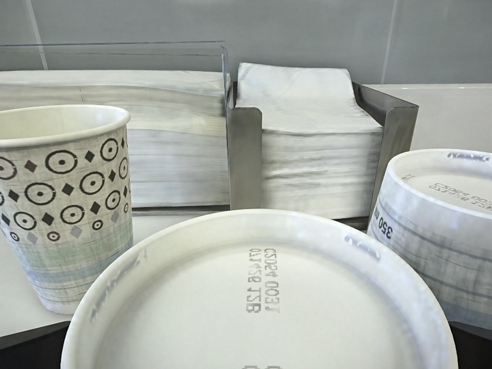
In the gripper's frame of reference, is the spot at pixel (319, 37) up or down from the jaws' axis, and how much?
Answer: The TCP, moving up or down in the gripper frame to center on the spot at pixel (319, 37), needs to go 21.3 cm up.
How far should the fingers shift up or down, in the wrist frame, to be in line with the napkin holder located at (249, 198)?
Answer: Move 3.0 cm up.
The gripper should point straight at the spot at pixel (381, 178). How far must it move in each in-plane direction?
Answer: Just 9.6 cm to the right and 4.6 cm up.
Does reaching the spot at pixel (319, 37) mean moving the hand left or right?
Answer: Confirmed: right.
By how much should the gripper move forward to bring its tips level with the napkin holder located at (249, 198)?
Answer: Close to 18.1 cm.
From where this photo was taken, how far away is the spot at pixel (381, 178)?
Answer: Estimated at 25.4 cm.
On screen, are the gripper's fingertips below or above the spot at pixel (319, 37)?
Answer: In the photo, the gripper's fingertips are below the spot at pixel (319, 37).
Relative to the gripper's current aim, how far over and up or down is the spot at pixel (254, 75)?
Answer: I'd say 0.6 cm to the left and 16.0 cm up.
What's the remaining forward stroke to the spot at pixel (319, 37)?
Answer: Close to 30.1 cm.
